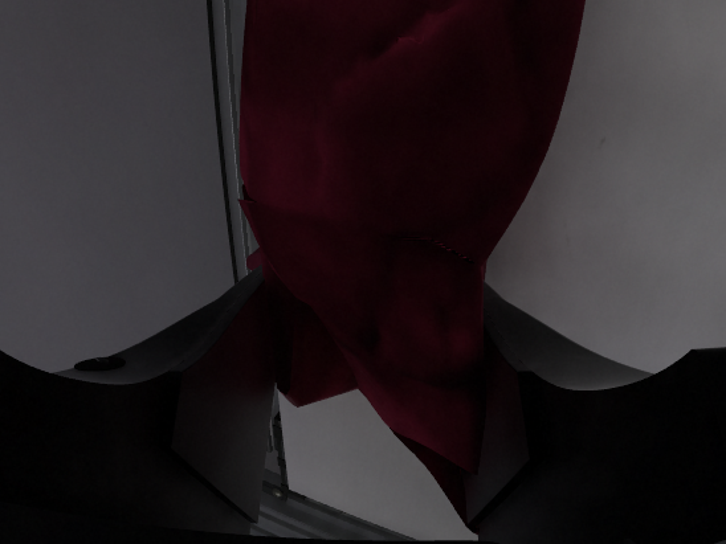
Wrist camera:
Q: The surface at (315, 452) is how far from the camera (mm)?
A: 304 millimeters
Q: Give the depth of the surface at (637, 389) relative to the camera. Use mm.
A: 44 millimeters
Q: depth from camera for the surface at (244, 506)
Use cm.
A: 11.3 centimeters
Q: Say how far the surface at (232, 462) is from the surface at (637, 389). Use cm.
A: 8.3 centimeters
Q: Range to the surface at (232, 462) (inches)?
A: 4.1 inches
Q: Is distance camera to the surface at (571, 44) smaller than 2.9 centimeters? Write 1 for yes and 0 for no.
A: 0
